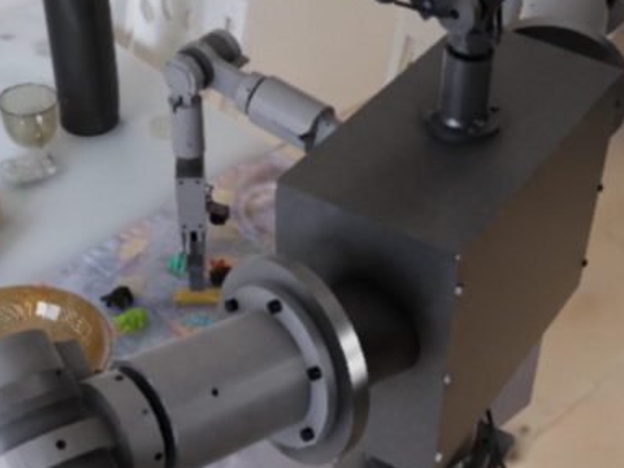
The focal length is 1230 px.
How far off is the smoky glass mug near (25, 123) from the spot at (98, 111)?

roughly 13 centimeters

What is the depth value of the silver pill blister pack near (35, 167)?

roughly 220 centimeters

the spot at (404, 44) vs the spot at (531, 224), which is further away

the spot at (404, 44)

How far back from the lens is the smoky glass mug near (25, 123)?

roughly 221 centimeters

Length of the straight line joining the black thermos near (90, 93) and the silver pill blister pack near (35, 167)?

roughly 16 centimeters

